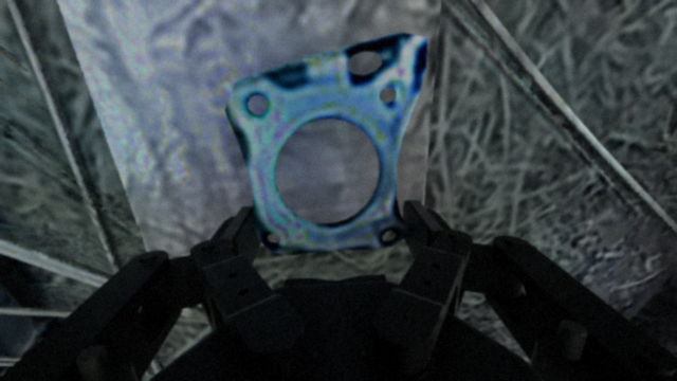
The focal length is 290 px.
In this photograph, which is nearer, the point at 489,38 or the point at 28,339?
the point at 489,38

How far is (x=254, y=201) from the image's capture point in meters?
0.13

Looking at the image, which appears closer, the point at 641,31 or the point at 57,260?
the point at 57,260

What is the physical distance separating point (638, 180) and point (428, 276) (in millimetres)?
254

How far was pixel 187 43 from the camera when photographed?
149mm

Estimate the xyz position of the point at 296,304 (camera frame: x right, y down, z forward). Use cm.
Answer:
(-1.1, 3.0, 7.7)

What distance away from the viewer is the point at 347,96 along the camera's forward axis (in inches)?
4.77

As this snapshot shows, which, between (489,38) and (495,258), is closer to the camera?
(495,258)

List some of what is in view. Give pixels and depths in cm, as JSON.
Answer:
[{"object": "metal gasket", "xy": [311, 86], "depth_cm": 11.9}, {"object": "long pale strip", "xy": [44, 256], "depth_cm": 15.6}]

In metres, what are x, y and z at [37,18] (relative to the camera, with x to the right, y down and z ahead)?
(-0.176, -0.101, 0.167)

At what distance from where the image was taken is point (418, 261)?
84 millimetres

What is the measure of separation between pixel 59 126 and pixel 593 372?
279mm

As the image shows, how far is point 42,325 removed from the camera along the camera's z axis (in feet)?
0.81

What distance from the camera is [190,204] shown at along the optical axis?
182mm

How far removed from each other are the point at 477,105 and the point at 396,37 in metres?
0.10

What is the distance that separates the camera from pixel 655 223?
235mm

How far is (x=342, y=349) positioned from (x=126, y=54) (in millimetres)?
177

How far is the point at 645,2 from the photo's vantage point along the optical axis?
0.18m
